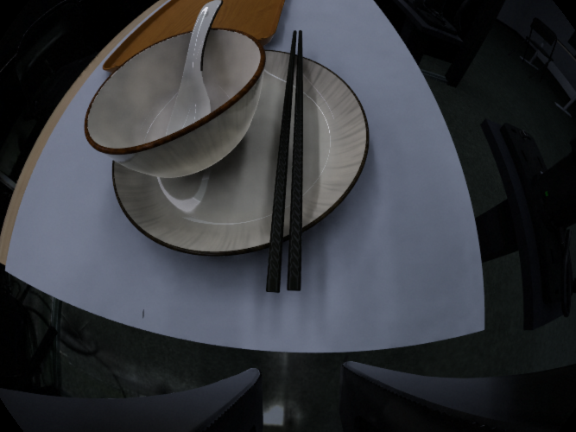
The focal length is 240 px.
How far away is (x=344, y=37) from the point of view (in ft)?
0.790

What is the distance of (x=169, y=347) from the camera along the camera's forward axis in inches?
25.87

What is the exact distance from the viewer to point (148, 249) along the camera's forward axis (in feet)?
0.469

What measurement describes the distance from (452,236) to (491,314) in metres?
0.981

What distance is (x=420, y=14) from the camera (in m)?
0.288

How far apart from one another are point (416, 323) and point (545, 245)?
0.159 metres

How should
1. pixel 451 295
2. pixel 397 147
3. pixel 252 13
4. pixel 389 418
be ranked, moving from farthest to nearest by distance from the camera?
pixel 252 13, pixel 397 147, pixel 451 295, pixel 389 418

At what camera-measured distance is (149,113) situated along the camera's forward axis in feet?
0.501

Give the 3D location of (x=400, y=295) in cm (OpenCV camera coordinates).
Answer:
(7.1, 5.0, 13.2)

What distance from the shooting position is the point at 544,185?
0.125 metres

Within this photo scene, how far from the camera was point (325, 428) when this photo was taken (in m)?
0.554

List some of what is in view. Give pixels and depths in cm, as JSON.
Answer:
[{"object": "black chopstick", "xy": [296, 227], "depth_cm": 11.0}, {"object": "white spoon", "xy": [199, 106], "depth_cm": 15.1}]

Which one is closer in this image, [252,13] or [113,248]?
[113,248]

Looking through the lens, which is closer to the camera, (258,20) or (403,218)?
(403,218)

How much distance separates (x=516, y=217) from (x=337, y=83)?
20.7 cm

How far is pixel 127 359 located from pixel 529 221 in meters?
1.112

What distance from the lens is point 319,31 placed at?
24.6 cm

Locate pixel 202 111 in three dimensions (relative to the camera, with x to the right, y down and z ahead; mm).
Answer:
(-62, -75, 151)
